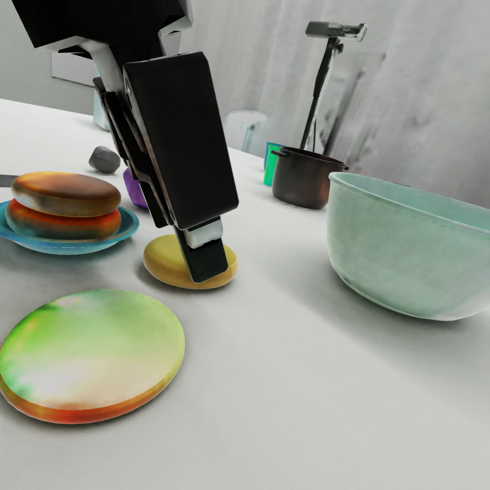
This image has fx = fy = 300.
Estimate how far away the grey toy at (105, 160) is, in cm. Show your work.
Actual span ~ 3.3 cm
Edges: (99, 171), (111, 150)
Span in pixels = sqrt((111 - 99)**2 + (171 - 150)**2) = 24 px
Depth = focal length * actual span / span in pixels = 300 * 3.3 / 24 = 41.2 cm
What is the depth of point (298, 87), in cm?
119.7
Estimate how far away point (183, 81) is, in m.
0.099
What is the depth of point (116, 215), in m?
0.223
